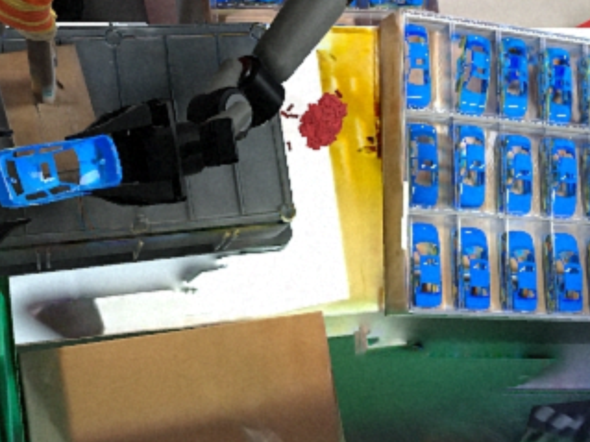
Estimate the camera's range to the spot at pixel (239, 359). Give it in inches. roughly 34.9 inches
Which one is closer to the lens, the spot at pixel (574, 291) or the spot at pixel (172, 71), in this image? the spot at pixel (172, 71)
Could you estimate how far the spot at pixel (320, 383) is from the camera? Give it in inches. roughly 36.2 inches
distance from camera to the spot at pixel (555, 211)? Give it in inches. roughly 45.3 inches
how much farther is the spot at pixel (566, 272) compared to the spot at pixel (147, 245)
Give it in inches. roughly 9.1 inches
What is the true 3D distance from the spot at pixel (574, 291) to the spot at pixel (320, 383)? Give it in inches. roughly 19.0 inches
